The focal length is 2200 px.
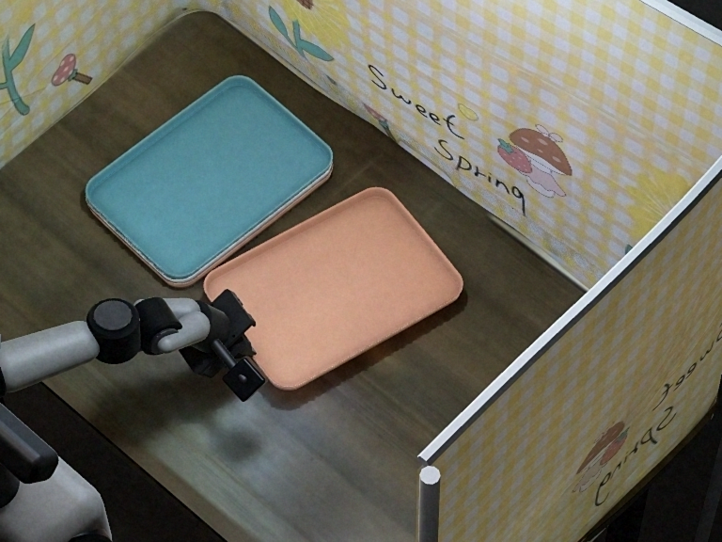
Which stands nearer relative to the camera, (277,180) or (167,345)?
(167,345)

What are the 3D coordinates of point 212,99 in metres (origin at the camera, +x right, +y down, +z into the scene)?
(-0.212, -0.246, 3.154)

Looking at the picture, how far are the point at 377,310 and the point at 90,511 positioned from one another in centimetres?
83.6

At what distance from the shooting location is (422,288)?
2.969 m

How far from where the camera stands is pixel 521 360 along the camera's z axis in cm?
216.6

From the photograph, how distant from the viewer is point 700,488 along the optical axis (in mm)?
3661

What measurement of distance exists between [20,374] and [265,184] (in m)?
0.575

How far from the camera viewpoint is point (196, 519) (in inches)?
111.86

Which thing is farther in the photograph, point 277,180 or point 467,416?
point 277,180

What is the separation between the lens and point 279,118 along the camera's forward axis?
3.135 metres

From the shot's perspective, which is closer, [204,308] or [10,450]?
[10,450]

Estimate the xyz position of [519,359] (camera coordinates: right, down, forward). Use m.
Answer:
(0.156, 0.088, 2.167)

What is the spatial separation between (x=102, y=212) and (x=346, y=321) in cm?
38.1

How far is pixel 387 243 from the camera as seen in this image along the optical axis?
301.0 centimetres

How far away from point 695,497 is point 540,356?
5.092 ft

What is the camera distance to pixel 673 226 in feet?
7.401

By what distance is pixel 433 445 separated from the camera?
6.945ft
